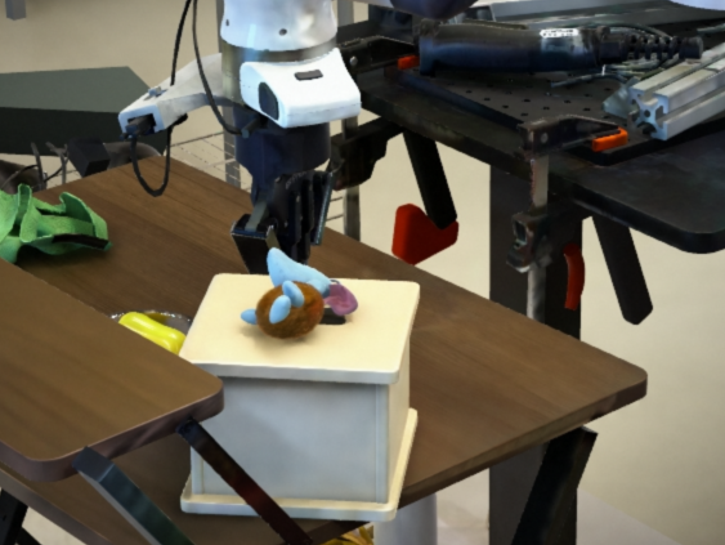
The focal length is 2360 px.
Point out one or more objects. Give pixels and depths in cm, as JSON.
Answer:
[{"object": "plush toy", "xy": [298, 316], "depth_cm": 158.0}, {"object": "black cylinder", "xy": [468, 54], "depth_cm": 210.7}]

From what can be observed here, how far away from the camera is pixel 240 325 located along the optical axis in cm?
161.6

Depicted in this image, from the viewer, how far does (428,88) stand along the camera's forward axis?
7.009ft

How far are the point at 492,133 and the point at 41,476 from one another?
735 mm

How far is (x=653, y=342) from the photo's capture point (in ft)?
11.24

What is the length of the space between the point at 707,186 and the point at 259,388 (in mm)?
519

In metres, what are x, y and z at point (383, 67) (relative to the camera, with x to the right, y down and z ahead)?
(0.019, -0.187, 2.155)

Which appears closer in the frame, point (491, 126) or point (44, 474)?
point (44, 474)

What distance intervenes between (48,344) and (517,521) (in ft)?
2.66

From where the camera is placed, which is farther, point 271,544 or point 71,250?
point 71,250

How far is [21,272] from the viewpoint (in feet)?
5.46

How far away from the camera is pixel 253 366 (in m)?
1.56

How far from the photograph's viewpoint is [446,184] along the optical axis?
2.25 metres

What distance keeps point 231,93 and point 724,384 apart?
1670mm

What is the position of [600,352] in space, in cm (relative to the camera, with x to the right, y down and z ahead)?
(18.4, 6.2, 182.3)

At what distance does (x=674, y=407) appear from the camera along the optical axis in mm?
3237

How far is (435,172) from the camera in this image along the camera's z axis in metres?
2.24

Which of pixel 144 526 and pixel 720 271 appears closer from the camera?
pixel 144 526
